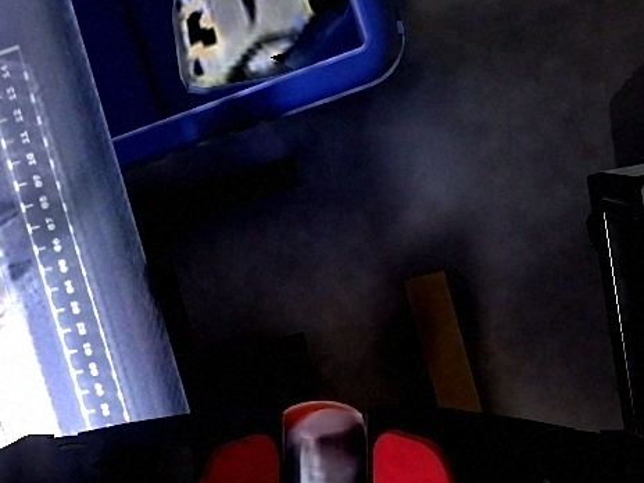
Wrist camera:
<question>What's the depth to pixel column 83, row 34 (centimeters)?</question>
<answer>86.8</answer>
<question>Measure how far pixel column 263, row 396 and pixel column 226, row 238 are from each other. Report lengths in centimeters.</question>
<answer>27.3</answer>
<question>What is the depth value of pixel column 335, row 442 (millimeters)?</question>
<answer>179</answer>
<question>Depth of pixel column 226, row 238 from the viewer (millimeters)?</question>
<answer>1047</answer>
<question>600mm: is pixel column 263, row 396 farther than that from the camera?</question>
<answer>yes</answer>
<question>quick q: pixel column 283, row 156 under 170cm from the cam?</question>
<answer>yes</answer>
